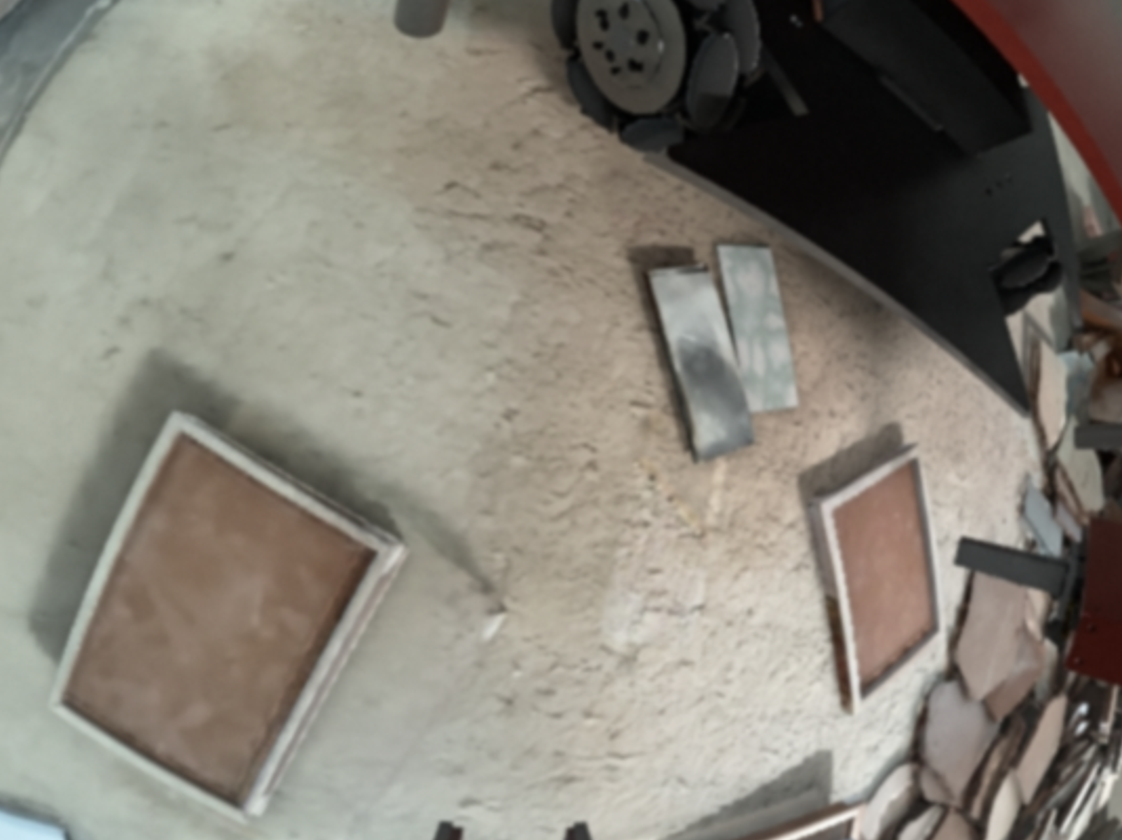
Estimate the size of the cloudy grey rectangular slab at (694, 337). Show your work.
Real size ≈ 12.4 cm
Edge pixels: (674, 264), (726, 455)
Size in the image = sqrt((726 - 674)^2 + (455 - 264)^2) = 198 px
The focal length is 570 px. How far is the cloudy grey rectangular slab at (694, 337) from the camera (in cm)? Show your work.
Depth = focal length * real size / size in the image = 570 * 12.4 / 198 = 35.7 cm
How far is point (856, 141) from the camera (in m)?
0.234
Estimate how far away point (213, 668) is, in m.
0.249
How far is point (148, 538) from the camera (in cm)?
24.2
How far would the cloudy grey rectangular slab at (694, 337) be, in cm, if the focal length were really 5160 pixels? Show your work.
Depth = focal length * real size / size in the image = 5160 * 12.4 / 198 = 323.2 cm
